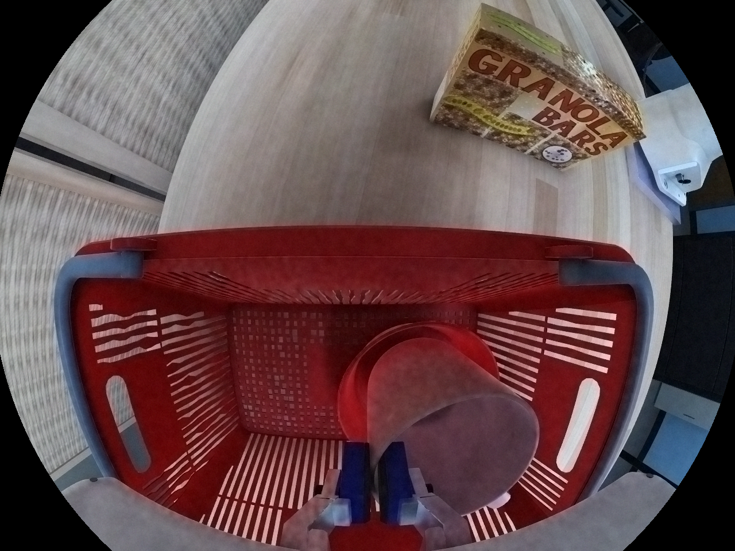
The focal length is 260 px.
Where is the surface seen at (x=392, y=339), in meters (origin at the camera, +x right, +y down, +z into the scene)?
(0.020, 0.051, 0.200)

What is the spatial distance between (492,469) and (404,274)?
0.124m

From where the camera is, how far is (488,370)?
167mm

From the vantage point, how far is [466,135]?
20.7 cm

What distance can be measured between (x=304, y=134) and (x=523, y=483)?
1.096ft

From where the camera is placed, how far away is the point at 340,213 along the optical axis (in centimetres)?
20.3

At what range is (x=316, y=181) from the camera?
0.662ft

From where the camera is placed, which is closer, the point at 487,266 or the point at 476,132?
the point at 487,266

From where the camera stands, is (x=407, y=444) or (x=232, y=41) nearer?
(x=407, y=444)

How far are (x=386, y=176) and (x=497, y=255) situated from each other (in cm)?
15.8

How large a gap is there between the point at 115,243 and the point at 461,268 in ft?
0.359

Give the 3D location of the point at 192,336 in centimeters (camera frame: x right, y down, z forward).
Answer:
(-16.3, 5.6, 19.8)

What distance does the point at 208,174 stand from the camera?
0.643ft

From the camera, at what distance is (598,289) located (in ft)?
0.314

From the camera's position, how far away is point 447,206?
0.208 metres

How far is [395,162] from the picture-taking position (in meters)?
0.205
